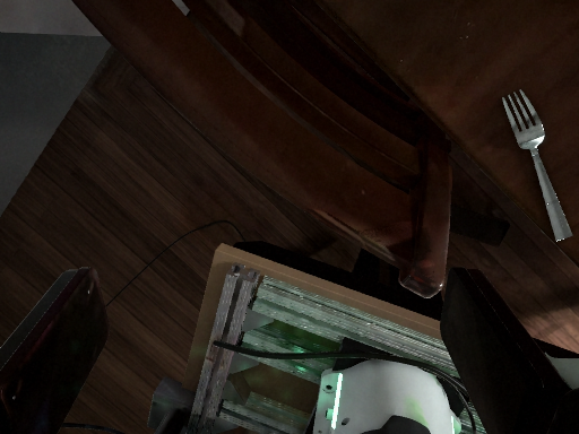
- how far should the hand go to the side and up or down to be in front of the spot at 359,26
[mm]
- 79 millimeters to the right, 36 millimeters up
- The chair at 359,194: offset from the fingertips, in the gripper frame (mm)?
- 67 millimeters to the right, 96 millimeters down, 261 millimeters forward
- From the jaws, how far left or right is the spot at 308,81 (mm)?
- 24 millimeters to the right
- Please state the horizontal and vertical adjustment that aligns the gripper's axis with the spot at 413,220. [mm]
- 117 millimeters to the right, 117 millimeters down
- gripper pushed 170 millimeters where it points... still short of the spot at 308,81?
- yes
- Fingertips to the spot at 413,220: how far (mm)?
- 301 millimeters
